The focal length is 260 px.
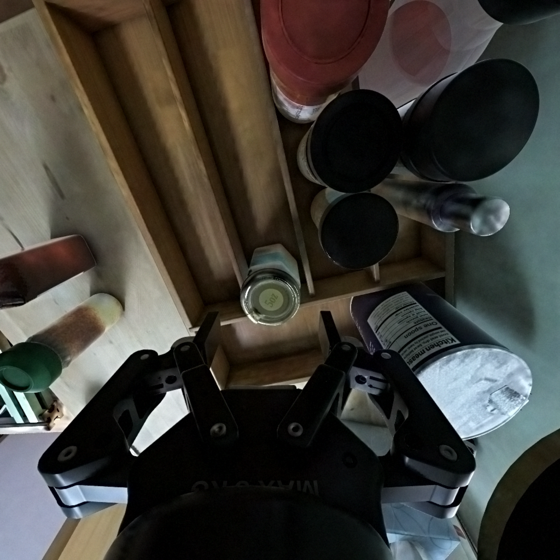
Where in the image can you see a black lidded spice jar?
[354, 139]

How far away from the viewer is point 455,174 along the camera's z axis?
0.12m

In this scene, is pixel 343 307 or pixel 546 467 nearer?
pixel 546 467

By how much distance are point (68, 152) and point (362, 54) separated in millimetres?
272

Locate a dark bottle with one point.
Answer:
[59, 260]

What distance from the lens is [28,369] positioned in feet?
0.66

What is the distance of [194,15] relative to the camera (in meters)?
0.20

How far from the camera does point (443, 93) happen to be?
0.352 ft

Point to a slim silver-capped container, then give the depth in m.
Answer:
[488,218], 0.111 m

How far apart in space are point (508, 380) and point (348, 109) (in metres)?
0.19

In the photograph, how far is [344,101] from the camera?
12.1 centimetres

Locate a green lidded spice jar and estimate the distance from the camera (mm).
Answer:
[70, 325], 244 mm

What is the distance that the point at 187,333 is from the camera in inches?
12.83

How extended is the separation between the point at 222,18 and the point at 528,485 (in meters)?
0.29

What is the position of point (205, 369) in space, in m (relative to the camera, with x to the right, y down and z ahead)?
(-0.033, 0.040, 0.113)

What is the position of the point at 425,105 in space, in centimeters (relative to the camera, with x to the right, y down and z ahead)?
(6.6, -7.9, 11.7)

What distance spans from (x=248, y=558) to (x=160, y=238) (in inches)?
9.31

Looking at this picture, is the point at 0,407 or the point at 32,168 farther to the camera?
the point at 0,407

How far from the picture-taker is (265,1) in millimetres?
108

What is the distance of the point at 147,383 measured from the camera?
128mm

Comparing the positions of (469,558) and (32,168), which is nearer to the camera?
(32,168)
